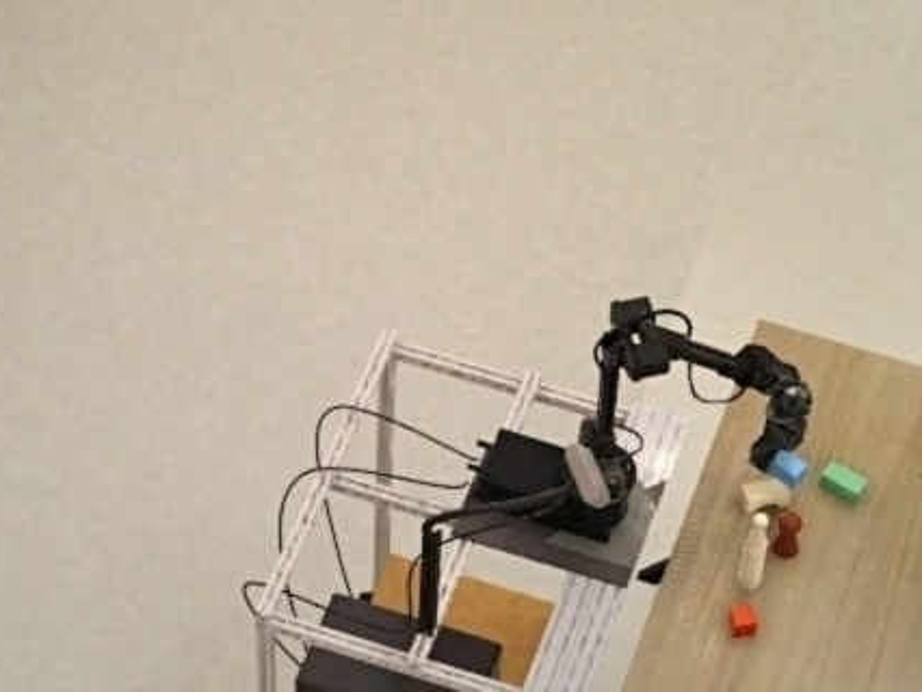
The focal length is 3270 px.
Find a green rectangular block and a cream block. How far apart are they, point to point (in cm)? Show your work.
Green rectangular block: at (851, 489), depth ≈ 435.0 cm
Cream block: at (752, 500), depth ≈ 433.7 cm
Difference across the image ≈ 13.5 cm
Depth difference = 435.0 - 433.7 = 1.3 cm
Straight-line distance = √(difference across the image² + depth difference²) = √(13.5² + 1.3²) = 13.6 cm
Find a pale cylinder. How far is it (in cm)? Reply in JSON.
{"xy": [747, 576], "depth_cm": 426.3}
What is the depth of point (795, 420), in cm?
424.2
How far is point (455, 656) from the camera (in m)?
4.508
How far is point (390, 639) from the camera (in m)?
4.523
